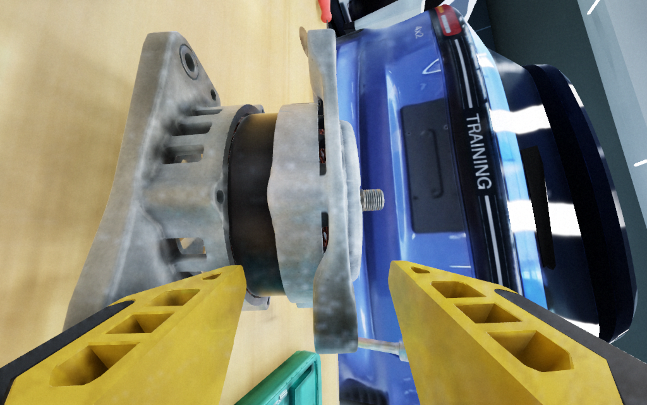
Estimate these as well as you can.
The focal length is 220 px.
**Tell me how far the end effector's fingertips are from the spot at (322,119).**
7.4 cm

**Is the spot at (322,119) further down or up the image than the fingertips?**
up

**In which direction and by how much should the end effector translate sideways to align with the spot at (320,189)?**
right: 0.2 cm

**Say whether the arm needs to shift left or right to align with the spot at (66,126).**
left

